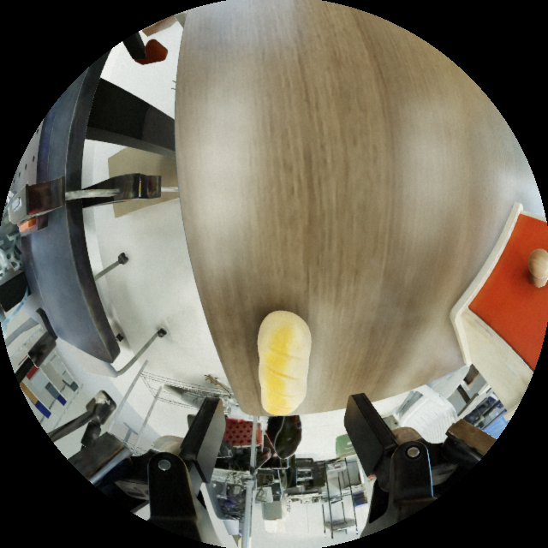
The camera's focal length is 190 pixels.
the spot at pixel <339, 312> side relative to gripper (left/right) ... right
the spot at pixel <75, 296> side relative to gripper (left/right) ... left
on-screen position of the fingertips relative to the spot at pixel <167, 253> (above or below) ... below
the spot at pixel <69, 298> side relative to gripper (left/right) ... left
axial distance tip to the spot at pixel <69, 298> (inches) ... 1
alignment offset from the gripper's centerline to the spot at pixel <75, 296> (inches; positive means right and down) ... -7, -2
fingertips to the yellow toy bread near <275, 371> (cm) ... 2
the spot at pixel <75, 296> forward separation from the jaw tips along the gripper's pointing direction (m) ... 0.02
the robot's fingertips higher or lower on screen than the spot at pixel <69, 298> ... lower
